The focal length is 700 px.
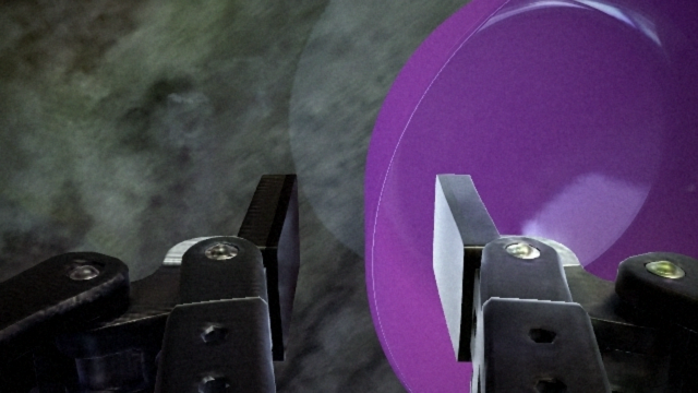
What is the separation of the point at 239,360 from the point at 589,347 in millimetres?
35

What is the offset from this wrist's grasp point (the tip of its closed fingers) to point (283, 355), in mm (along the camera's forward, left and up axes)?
(-32, 14, -22)

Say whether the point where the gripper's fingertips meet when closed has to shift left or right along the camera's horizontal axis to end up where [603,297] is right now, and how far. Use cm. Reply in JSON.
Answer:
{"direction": "right", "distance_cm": 3.3}

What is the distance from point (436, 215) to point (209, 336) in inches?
3.04

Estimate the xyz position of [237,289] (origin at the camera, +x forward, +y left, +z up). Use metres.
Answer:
(0.091, 0.015, -0.012)

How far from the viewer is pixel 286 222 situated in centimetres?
12.3

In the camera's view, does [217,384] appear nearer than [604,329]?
Yes

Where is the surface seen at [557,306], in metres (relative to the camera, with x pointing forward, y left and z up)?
(0.079, -0.023, -0.012)

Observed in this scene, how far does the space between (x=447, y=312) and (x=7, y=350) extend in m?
0.075

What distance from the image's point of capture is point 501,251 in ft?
0.334

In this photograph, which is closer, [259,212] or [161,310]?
[161,310]

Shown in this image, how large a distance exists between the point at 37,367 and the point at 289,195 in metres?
0.051

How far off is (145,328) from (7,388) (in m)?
0.019

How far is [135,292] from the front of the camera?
4.07 inches

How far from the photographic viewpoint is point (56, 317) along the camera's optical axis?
0.291 ft

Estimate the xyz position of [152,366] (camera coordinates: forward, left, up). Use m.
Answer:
(0.099, 0.028, -0.024)

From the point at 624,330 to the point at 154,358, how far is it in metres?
0.065

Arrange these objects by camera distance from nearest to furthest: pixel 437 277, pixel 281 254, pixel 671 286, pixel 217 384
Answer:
1. pixel 217 384
2. pixel 671 286
3. pixel 281 254
4. pixel 437 277

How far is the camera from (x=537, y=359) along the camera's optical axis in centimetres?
6.9

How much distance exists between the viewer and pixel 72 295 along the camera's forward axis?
0.091 meters

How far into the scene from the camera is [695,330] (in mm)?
89

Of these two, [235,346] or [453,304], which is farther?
[453,304]

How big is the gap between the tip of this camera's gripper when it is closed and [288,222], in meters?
0.026

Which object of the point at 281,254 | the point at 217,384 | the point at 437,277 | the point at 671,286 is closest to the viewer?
the point at 217,384

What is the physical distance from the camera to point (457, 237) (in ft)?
0.389

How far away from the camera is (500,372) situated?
6.7 cm
